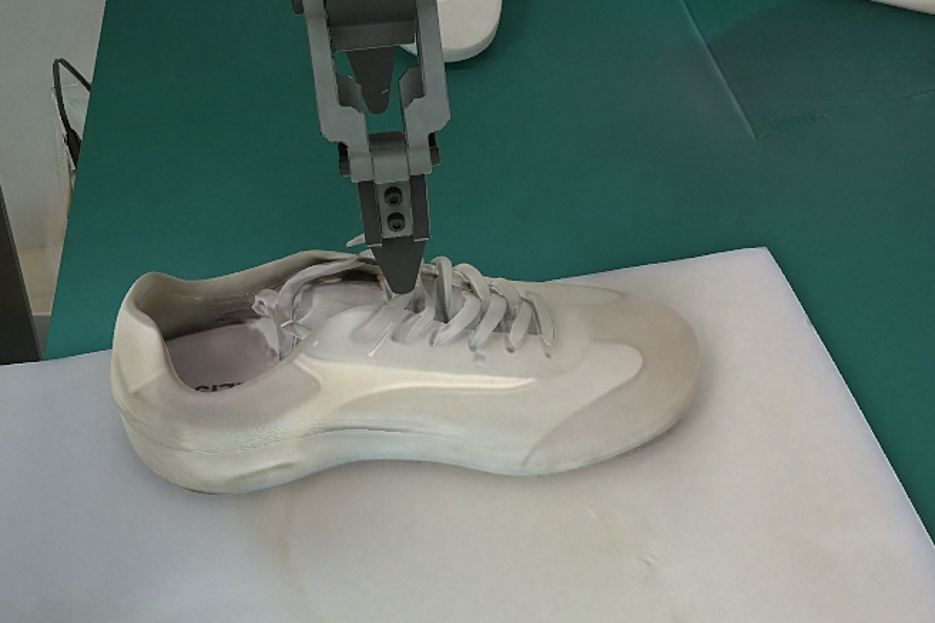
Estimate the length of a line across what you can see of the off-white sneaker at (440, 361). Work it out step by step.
Real size: about 23.6 cm
Edge pixels: (109, 382), (701, 345)
Size in pixels = sqrt((701 - 109)^2 + (382 - 345)^2) = 593 px
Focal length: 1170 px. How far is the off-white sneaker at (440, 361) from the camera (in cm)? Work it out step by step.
Depth = focal length * real size / size in pixels = 1170 * 23.6 / 593 = 46.6 cm
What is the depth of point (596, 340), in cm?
47.1
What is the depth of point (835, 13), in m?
0.734
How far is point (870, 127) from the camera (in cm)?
65.1
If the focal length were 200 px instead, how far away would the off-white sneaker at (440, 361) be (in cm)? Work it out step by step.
Depth = focal length * real size / size in pixels = 200 * 23.6 / 593 = 8.0 cm
